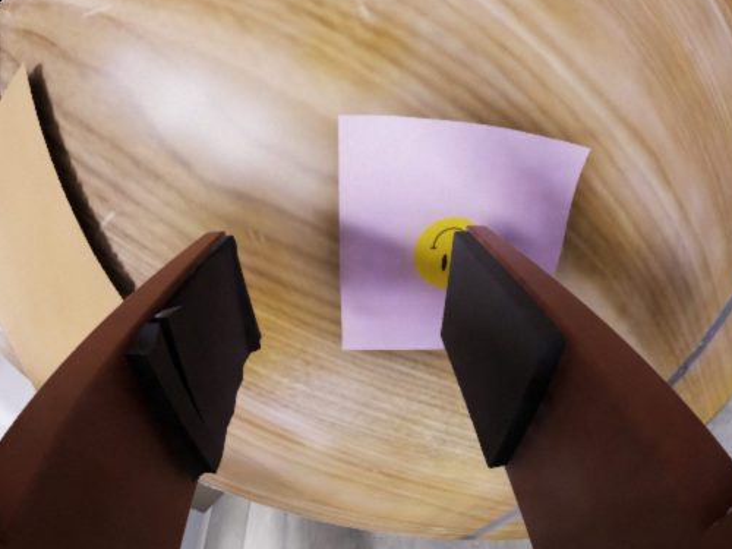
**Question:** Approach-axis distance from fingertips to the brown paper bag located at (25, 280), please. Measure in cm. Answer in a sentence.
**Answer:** Looking down the gripper's axis, the fingertips are behind the brown paper bag located at (25, 280) by 2.9 cm.

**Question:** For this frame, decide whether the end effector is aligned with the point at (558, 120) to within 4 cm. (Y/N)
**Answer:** N

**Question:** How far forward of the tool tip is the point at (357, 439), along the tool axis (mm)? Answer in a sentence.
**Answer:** The forward distance from the fingertips along the gripper's pointing direction to the point at (357, 439) is 34 mm.

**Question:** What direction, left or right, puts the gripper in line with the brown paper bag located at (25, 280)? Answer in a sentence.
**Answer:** To bring the tool in line with the brown paper bag located at (25, 280), nudge it left.

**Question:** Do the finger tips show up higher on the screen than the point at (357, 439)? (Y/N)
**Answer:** Y.

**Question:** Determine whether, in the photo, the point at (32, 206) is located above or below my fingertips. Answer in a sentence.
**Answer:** In the photo, the point at (32, 206) is above the fingertips.

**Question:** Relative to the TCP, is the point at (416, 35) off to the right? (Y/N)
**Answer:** Y

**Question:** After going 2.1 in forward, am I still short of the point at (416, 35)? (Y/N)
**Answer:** N

